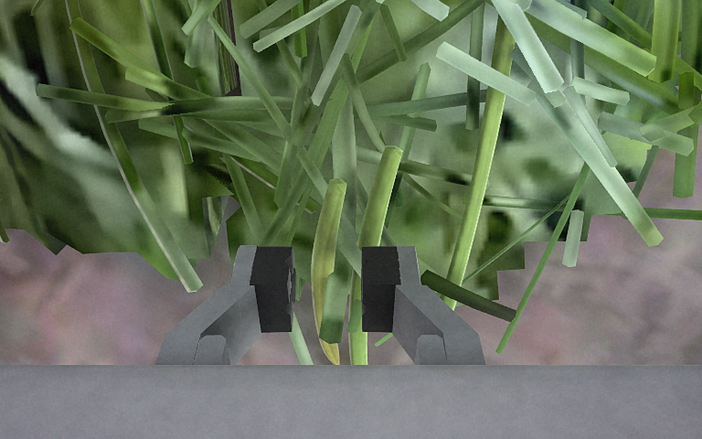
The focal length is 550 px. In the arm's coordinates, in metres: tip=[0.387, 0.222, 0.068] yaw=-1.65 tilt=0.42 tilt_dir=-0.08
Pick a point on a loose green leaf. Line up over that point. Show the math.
Loose green leaf: at (480, 185)
Where the gripper would land: (329, 254)
Error right in the image ≈ 0.046 m
Error up in the image ≈ 0.019 m
Image right, in the arm's axes = (cos(yaw), sin(yaw)) = (cos(-1.65), sin(-1.65)) = (-0.079, -0.997)
Image up, in the arm's axes = (-sin(yaw), cos(yaw)) = (0.997, -0.079)
Move = error right × image right + error up × image up = 0.046 × (-0.079, -0.997) + 0.019 × (0.997, -0.079) = (0.015, -0.047) m
Goal = tip + move = (0.387, 0.222) + (0.015, -0.047) = (0.402, 0.175) m
Length of the move = √(0.015² + (-0.047)²) = 0.049 m
Lined up before moving (within 0.02 m)? 0.049 ≥ 0.02, so no
